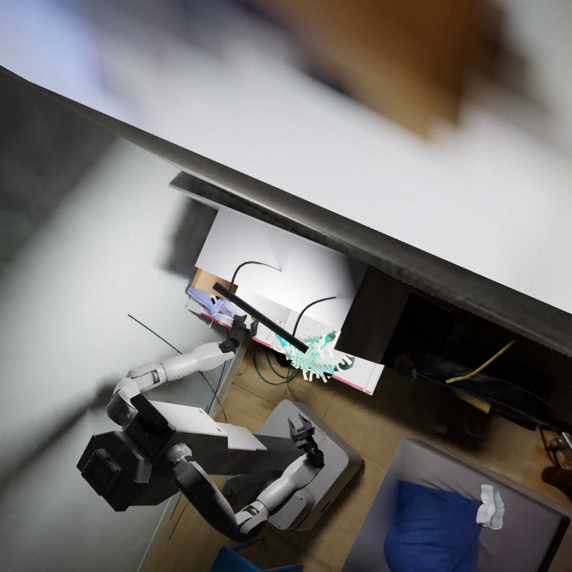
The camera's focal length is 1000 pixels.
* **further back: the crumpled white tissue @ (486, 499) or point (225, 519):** The crumpled white tissue @ (486, 499)
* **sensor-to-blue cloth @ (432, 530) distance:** 15 ft
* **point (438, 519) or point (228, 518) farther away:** Point (438, 519)
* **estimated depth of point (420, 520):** 16 ft
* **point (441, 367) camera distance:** 15 ft
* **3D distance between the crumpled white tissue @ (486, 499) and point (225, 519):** 4 ft
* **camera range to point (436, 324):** 16 ft
